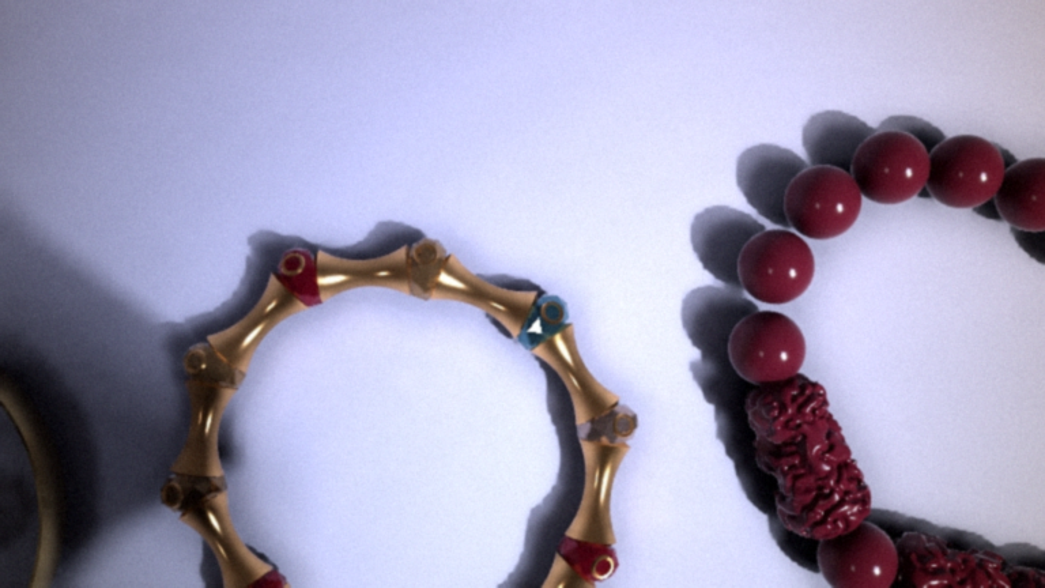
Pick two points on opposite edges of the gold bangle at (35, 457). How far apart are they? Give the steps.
Physical size ≈ 3.0 cm
Edges: (25, 390), (54, 578)
Apparent size = √((54 - 25)² + (578 - 390)²) = 190 px
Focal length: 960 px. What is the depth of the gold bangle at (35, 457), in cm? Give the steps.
Depth = focal length · physical size / apparent size = 960 · 3.0 / 190 = 15.2 cm
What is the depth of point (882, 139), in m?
0.15
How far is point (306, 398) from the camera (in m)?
0.16
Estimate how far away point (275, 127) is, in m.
0.16
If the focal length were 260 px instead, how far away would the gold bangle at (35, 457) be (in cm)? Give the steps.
Depth = focal length · physical size / apparent size = 260 · 3.0 / 190 = 4.1 cm
